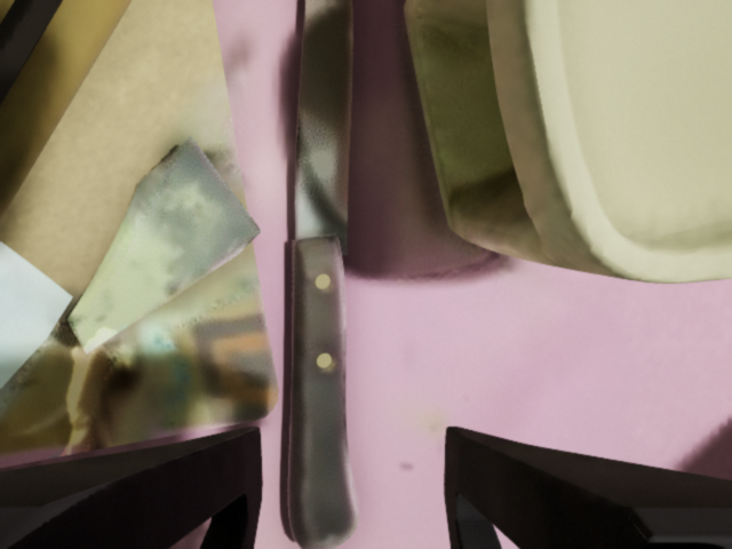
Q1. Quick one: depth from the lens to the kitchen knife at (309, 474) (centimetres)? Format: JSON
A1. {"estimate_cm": 19.8}

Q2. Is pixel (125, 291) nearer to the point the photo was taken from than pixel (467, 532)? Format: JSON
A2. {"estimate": false}

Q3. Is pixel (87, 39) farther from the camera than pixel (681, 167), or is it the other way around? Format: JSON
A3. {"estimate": "pixel (87, 39)"}

